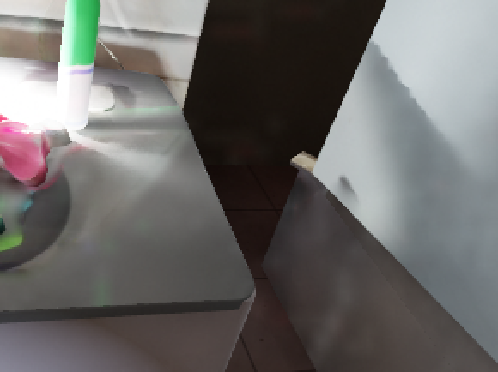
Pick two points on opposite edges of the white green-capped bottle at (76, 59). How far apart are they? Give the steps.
Actual size ≈ 5.6 cm
Edges: (60, 58), (94, 61)
Size in the image = √((94 − 60)² + (61 − 58)²) = 34 px
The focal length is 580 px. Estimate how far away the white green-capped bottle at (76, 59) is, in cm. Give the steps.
Depth = focal length × actual size / size in the image = 580 × 5.6 / 34 = 95.5 cm
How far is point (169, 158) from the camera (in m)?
1.064
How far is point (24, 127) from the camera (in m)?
0.967
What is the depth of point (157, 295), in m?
0.818
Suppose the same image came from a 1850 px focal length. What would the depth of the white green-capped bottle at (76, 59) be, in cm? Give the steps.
Depth = focal length × actual size / size in the image = 1850 × 5.6 / 34 = 304.7 cm
